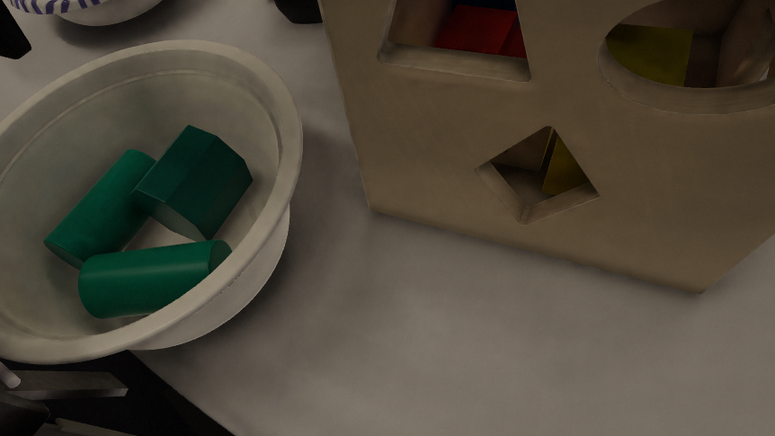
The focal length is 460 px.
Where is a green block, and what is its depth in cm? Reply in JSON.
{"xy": [191, 200], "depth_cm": 20.2}
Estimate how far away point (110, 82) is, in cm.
22.2
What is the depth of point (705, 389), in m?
0.161
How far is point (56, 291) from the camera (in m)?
0.213
